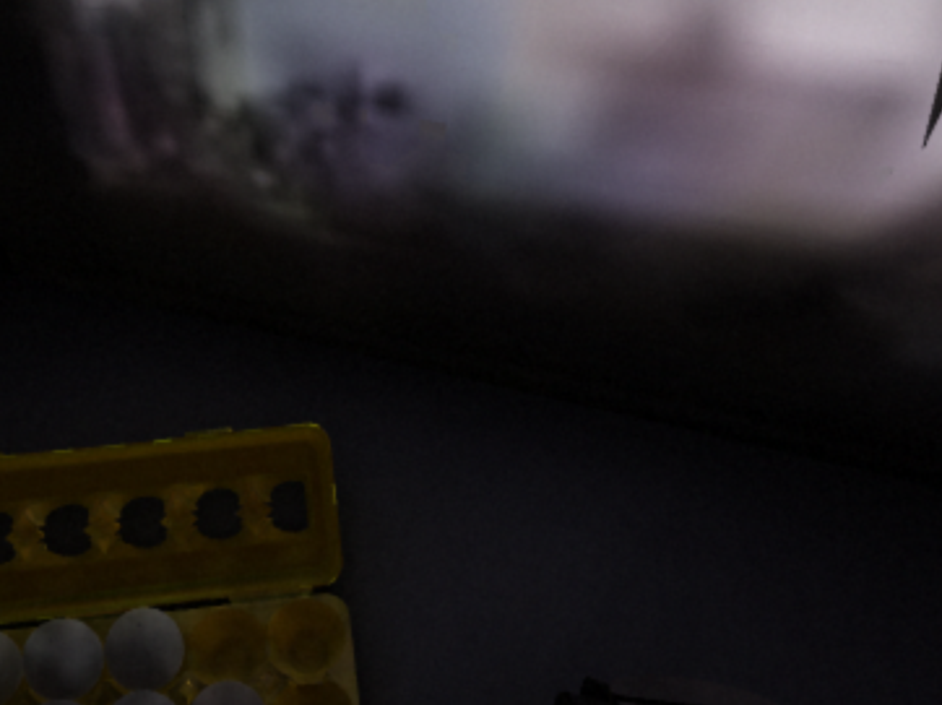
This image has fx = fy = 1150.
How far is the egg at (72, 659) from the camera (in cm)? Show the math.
Actual size ≈ 4.2 cm
Edge pixels: (20, 659), (103, 659)
Size in pixels = 103 − 20 = 83 px
Depth = focal length × actual size / size in pixels = 1150 × 4.2 / 83 = 58.2 cm
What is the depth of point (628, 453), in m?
0.726
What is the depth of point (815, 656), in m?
0.645
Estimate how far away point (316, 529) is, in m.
0.681
